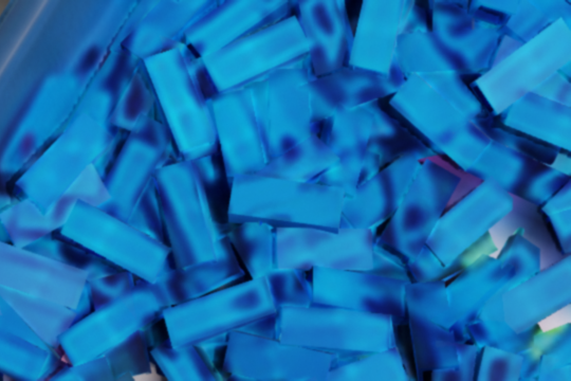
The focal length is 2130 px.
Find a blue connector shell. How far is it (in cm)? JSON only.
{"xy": [270, 198], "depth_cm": 45.8}
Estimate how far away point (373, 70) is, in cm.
47.0
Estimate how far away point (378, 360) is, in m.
0.452
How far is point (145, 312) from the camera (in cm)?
46.7
